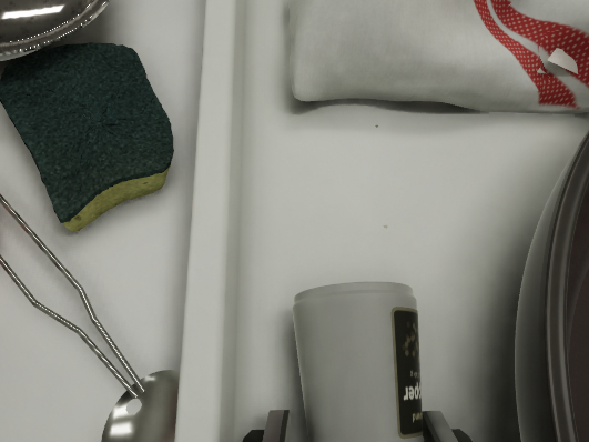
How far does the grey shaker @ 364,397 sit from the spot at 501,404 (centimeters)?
About 7.4 centimeters apart.
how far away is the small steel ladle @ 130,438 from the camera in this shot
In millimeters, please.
It's 171 millimeters away.
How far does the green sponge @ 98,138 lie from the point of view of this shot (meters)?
The depth is 0.194 meters.
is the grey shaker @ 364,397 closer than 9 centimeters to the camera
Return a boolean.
false
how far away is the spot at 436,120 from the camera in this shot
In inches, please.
Estimated at 9.2 inches.
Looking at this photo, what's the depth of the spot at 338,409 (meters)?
0.148 meters.
